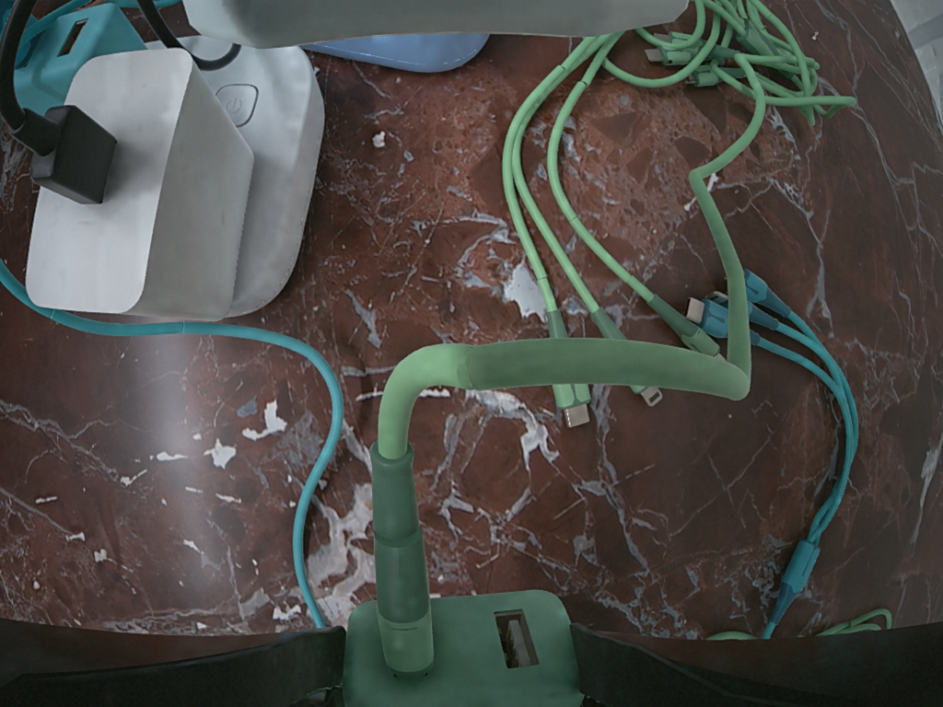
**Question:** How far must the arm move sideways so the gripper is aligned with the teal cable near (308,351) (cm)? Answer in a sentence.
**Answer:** The left/right gap between the gripper fingers and the teal cable near (308,351) measures 4.7 cm left.

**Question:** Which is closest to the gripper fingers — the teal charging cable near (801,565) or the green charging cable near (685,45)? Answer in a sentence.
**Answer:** Of the teal charging cable near (801,565) and the green charging cable near (685,45), the one with less distance to the fingertips is the teal charging cable.

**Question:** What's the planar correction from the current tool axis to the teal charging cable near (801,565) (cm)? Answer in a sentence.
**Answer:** Aligning the claw with the teal charging cable near (801,565) in gripper coordinates takes 16.0 cm right and 3.0 cm down.

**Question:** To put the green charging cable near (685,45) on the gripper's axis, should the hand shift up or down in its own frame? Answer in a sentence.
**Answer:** In gripper coordinates, the vertical direction toward the green charging cable near (685,45) is up.

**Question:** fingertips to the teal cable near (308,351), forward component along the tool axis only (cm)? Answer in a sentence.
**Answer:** Looking down the gripper's axis, the fingertips are behind the teal cable near (308,351) by 5.5 cm.

